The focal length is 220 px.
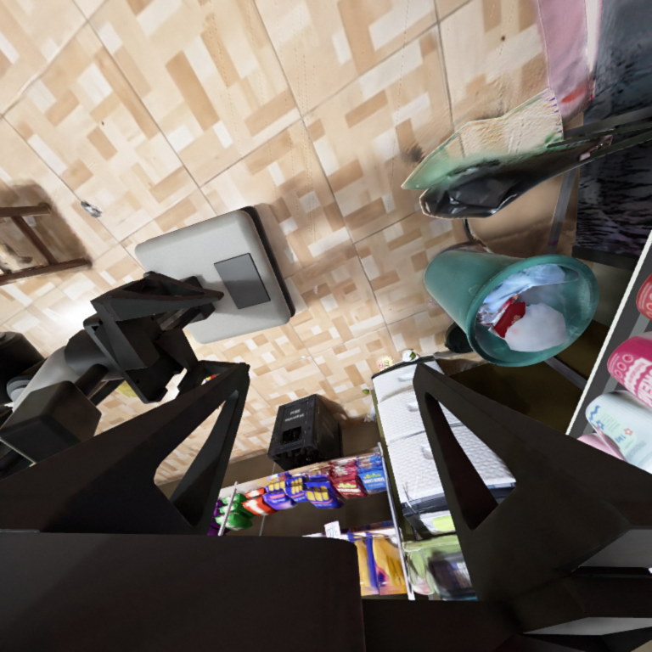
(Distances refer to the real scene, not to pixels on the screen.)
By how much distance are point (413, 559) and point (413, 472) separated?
0.26 metres

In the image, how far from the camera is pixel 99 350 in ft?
0.65

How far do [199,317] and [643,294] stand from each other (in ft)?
3.50

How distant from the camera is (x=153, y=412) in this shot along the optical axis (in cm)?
6.6

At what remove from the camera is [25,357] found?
0.22 meters

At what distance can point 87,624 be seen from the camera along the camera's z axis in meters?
0.03

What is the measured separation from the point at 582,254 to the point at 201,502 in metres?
1.47

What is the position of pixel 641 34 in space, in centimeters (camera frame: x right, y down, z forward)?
(81.6, -75.4, 55.6)

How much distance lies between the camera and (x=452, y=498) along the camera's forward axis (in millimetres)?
82

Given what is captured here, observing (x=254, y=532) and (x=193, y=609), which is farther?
(x=254, y=532)

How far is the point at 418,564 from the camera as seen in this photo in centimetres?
70.7

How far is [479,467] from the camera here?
72.3 centimetres

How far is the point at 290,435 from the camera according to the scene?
1380 millimetres

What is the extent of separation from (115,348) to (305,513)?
1.58m

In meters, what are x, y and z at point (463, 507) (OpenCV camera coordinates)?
(0.050, 0.066, 0.078)

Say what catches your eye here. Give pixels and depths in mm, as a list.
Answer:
- blue snack bag (366,467): 1052 mm
- wooden stool (8,212): 787 mm
- red snack bag (344,486): 1036 mm
- teal waste bucket (547,291): 702 mm

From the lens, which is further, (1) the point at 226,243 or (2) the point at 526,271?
(1) the point at 226,243

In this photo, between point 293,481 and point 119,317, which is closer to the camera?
point 119,317
